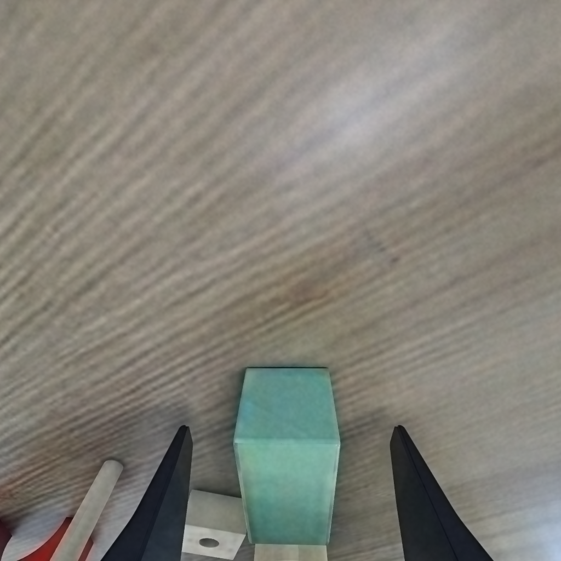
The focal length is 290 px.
Input: Which one is closer to the lens, the spot at pixel column 206, row 23 or the thin wooden peg at pixel column 91, row 516, in this image?
Output: spot at pixel column 206, row 23
Input: For the log: distance between the spot at pixel column 493, row 407 and the thin wooden peg at pixel column 91, row 516? I need it in cm. A rough figure will do. Just the number.
Output: 16
Input: how far away is the spot at pixel column 413, row 113 from the camera in this shot
I need it in cm. A rough figure will do. Just the number.
Output: 7
Input: i need the depth for the spot at pixel column 105, row 471
I need it in cm. A rough figure will do. Just the number.
Output: 13
Input: How far does the spot at pixel column 209, row 481 lie from the point of view of this shot? I need it in cm. A rough figure will do. Just the number.
Output: 14
Input: What is the depth value of the spot at pixel column 181, row 293? I need it in cm. A rough figure will do. Just the number.
Output: 9
Input: Say how far the spot at pixel column 413, row 113 is from the spot at pixel column 105, row 471. I need it in cm. A rough figure will do. Just the number.
Output: 17
Input: What's farther from the viewpoint: the spot at pixel column 493, row 407 or the spot at pixel column 557, row 193?
Output: spot at pixel column 493, row 407
